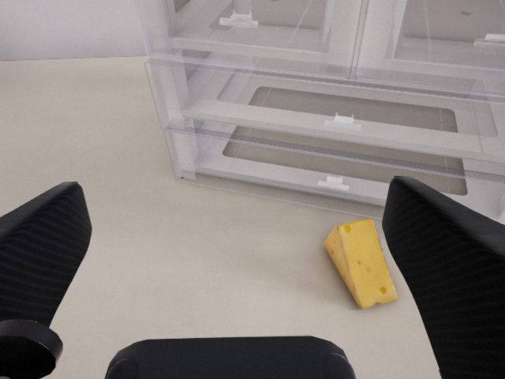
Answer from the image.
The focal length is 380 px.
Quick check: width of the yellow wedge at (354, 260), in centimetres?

4.0 centimetres.

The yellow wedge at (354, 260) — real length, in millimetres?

70 millimetres.

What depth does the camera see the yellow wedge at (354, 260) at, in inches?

12.1 inches.

